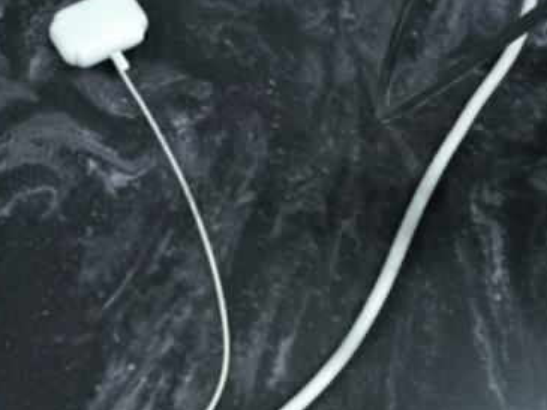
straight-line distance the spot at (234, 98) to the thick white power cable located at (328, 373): 190 mm
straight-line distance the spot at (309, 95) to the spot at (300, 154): 44 mm
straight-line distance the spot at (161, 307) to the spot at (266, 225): 81 mm
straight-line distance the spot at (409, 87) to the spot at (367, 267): 129 mm
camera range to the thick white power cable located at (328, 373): 646 mm
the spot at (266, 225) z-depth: 694 mm
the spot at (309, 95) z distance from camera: 736 mm
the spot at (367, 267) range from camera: 686 mm
